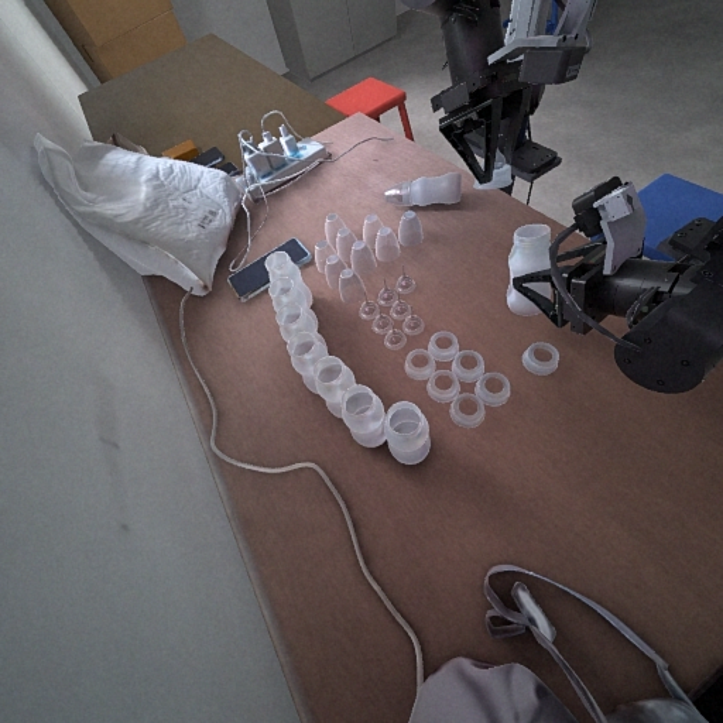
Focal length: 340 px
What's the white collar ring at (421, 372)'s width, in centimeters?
4.0 centimeters

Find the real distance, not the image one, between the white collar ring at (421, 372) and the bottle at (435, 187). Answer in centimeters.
37.4 centimeters

